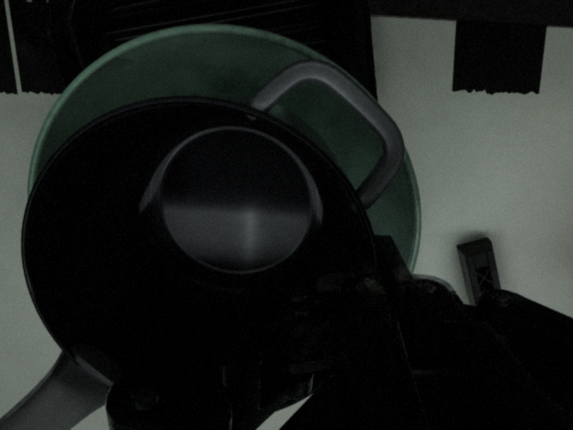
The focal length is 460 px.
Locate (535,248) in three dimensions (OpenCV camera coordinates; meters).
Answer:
(0.152, 0.020, 0.280)

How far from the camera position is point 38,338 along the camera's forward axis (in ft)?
1.051

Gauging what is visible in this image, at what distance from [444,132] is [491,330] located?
177 millimetres

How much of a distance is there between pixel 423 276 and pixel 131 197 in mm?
142

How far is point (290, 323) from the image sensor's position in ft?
0.379

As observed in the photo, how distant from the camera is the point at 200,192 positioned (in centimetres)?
22.5

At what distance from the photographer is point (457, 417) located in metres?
0.087

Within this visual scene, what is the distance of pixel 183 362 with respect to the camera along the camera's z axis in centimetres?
9.4

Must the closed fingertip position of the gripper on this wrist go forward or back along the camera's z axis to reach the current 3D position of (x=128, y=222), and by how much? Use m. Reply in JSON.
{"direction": "forward", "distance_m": 0.049}

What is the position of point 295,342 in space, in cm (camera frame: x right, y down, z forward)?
(0.2, 3.3, 12.0)

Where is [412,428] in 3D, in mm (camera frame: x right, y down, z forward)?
(21, 35, 76)

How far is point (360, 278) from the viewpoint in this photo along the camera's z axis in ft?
0.430

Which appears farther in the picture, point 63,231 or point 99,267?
point 99,267

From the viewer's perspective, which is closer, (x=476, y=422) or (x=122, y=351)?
(x=476, y=422)

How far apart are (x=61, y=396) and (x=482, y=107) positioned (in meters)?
0.244

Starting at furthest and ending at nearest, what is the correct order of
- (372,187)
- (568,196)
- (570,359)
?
1. (568,196)
2. (372,187)
3. (570,359)

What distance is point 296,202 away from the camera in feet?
0.734

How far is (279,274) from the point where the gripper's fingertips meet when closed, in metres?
0.071

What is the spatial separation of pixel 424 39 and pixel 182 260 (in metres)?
0.172

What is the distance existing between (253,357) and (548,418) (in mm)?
58

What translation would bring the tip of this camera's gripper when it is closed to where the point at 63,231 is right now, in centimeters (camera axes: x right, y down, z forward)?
(-11.1, -1.2, 0.0)

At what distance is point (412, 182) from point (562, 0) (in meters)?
0.970

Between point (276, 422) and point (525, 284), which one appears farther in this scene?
point (276, 422)

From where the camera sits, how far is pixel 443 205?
0.274 m

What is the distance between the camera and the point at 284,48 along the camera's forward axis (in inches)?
6.90

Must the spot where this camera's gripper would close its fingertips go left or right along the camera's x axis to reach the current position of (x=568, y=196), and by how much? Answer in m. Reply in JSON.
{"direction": "right", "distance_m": 0.137}

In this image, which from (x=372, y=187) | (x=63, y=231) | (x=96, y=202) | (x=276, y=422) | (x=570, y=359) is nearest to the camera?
(x=570, y=359)
